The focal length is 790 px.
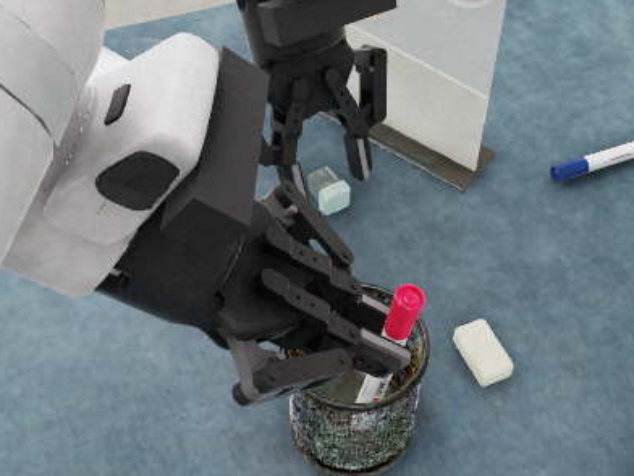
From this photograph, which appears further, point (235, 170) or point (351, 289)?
point (351, 289)

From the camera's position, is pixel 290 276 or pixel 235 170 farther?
pixel 290 276

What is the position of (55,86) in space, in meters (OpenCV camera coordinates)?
(-0.077, -0.045, 0.234)

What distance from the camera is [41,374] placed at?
0.57 meters

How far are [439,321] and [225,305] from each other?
0.27 meters

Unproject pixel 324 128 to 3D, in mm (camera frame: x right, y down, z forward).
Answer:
(7, -102, 734)

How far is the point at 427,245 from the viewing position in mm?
644

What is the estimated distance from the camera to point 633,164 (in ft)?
2.30

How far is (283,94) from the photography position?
595 mm

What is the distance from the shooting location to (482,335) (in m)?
0.57

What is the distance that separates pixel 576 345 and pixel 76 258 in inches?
15.56

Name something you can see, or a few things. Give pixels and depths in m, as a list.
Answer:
- small pale green block (338, 196): 0.653 m
- cream eraser (479, 335): 0.570 m

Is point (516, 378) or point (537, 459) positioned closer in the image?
point (537, 459)

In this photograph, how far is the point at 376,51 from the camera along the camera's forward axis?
61.7cm

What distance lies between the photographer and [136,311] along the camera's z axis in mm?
604

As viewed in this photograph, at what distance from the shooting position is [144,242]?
1.096 feet

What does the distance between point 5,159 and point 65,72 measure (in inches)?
1.35

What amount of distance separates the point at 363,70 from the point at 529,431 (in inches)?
11.79
